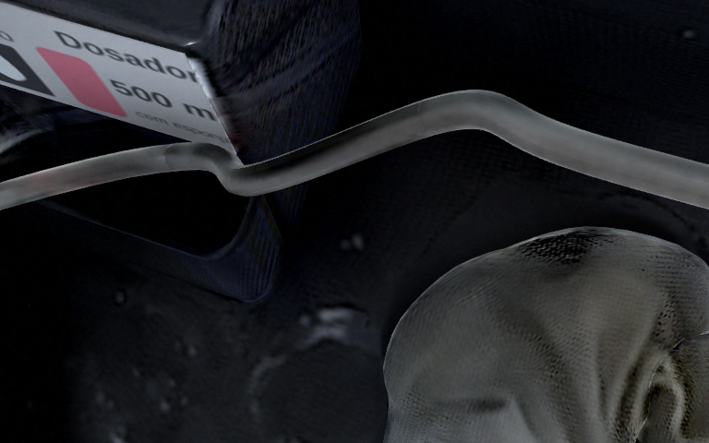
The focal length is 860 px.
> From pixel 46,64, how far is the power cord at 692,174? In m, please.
around 0.162 m
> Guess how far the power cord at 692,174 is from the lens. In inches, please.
around 4.5 in
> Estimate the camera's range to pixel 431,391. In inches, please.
around 9.8 in
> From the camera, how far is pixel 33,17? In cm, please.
around 19.0 cm
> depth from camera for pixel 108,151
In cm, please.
around 27.5 cm
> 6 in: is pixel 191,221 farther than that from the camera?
yes
